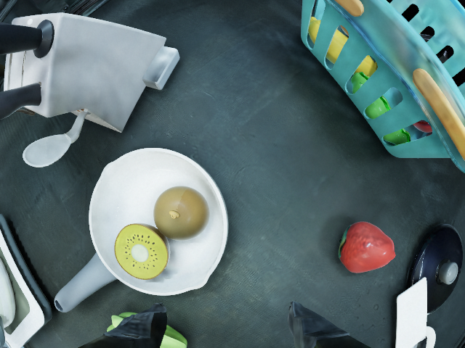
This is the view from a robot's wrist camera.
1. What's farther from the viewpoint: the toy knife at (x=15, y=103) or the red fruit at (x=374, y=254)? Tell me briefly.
The red fruit lies farther out.
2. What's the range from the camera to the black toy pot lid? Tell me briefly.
I'd estimate 16.9 centimetres.
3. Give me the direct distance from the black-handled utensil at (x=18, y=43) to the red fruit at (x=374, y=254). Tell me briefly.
Best guess: 26.5 centimetres.
